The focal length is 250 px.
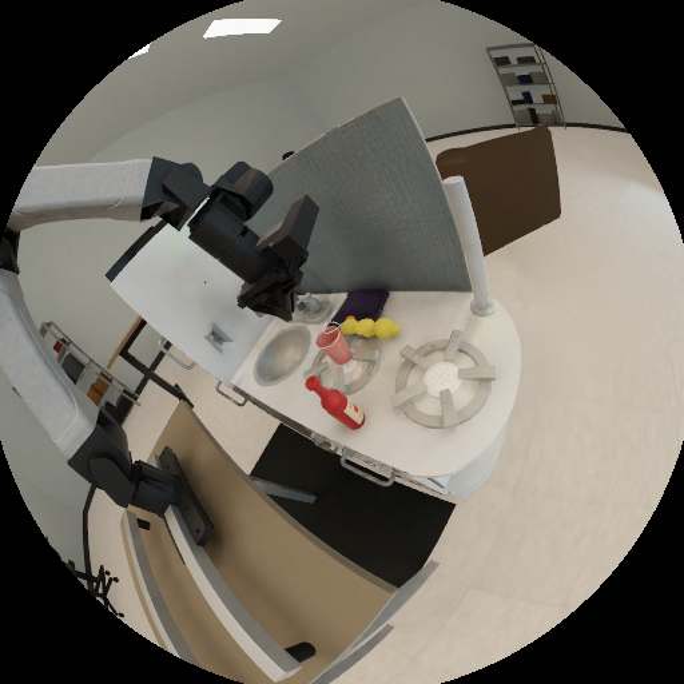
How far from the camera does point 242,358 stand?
58.9cm

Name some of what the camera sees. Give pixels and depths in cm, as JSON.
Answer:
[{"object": "sink bowl", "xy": [281, 365], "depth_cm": 58.1}, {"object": "red cup", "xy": [341, 357], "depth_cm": 37.7}]

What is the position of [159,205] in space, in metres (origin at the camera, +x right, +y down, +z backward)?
(-0.192, -0.144, -0.179)

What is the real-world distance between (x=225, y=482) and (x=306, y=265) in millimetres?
461

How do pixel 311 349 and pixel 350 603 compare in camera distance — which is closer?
pixel 350 603

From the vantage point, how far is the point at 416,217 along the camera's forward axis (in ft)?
1.02

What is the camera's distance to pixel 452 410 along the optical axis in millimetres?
248

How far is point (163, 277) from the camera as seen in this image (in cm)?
41.5

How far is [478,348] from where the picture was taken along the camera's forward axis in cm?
30.2

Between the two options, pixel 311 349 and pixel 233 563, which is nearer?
pixel 233 563

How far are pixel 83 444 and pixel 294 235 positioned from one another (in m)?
0.30

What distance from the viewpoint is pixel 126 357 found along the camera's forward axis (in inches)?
54.96

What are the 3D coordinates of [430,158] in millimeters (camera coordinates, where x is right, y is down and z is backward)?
(108, -223, -225)

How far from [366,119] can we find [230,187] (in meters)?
0.19

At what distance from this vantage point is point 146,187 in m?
0.15

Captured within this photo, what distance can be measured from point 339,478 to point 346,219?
797 millimetres

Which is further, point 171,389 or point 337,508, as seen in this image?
point 171,389

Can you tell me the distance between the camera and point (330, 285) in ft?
1.83
